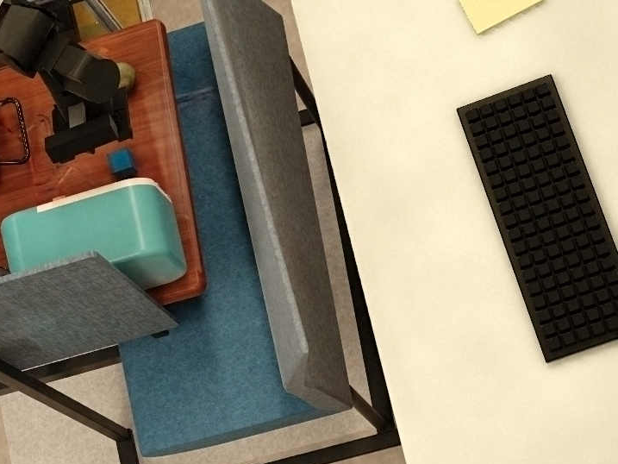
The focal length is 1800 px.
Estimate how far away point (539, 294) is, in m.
2.287
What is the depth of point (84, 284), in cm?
229.5
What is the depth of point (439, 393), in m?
2.306
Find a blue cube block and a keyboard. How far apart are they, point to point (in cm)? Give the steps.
Blue cube block: pixel (118, 164), depth ≈ 249.7 cm
Keyboard: pixel (528, 199), depth ≈ 231.0 cm
Gap in the image plane ≈ 53.6 cm
Depth gap = 249.7 − 231.0 = 18.7 cm
Straight-line distance = √(gap in the image plane² + depth gap²) = √(53.6² + 18.7²) = 56.8 cm
